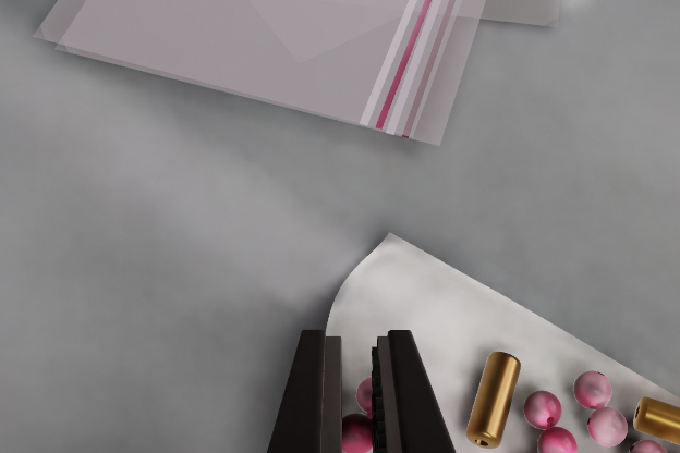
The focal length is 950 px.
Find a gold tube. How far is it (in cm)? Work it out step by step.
Location: (498, 393)
Edge pixels: (480, 447), (506, 353)
Size in the image = √((506 − 480)² + (447 − 353)²) = 98 px
Actual size ≈ 2.0 cm
Depth = focal length × actual size ÷ size in the image = 950 × 2.0 ÷ 98 = 19.4 cm
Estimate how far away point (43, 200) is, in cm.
23.6
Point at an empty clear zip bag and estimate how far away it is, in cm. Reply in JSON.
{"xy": [464, 34], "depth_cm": 26.0}
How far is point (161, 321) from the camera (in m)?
0.216
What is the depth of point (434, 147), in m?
0.245
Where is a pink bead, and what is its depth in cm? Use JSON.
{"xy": [616, 426], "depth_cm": 19.1}
